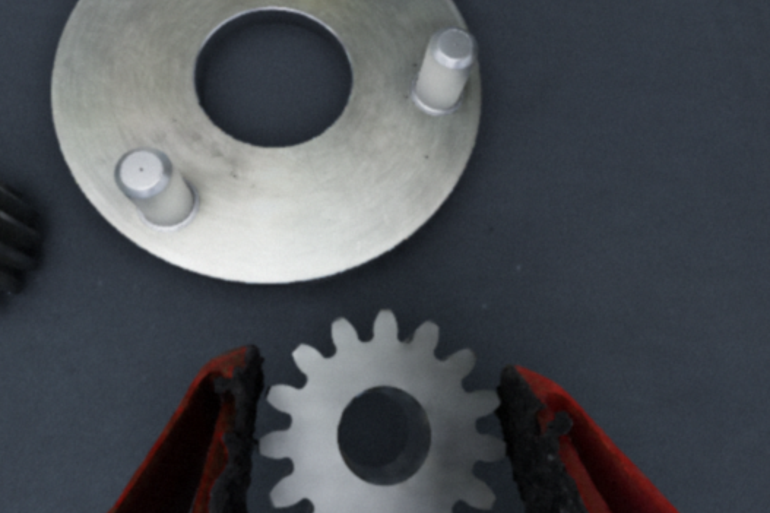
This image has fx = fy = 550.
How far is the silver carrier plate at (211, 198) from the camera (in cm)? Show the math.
True size: about 13.6 cm
Edges: (79, 1), (452, 188)
Size in pixels = sqrt((452 - 79)^2 + (188 - 1)^2) = 417 px
Distance = focal length * true size / size in pixels = 550 * 13.6 / 417 = 17.9 cm
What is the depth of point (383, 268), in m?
0.172
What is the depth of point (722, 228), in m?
0.186
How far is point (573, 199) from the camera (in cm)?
18.4
